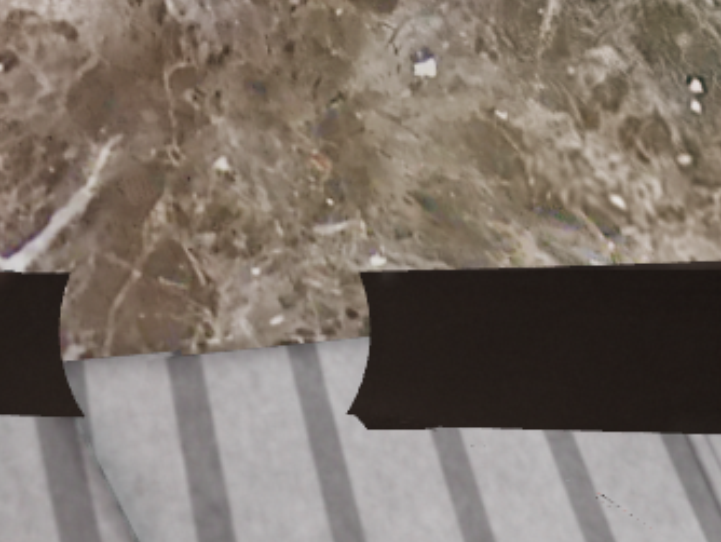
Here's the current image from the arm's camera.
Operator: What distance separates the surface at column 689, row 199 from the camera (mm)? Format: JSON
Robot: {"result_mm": 246}
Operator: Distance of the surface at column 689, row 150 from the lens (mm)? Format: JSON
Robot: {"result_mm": 256}
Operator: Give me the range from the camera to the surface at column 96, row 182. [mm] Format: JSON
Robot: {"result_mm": 200}
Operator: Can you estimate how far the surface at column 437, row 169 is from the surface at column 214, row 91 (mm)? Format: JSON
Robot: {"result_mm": 60}
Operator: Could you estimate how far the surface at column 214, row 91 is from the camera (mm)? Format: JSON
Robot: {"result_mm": 225}
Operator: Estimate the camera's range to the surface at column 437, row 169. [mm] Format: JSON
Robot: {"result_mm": 229}
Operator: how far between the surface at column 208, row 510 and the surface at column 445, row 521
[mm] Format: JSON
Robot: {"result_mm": 48}
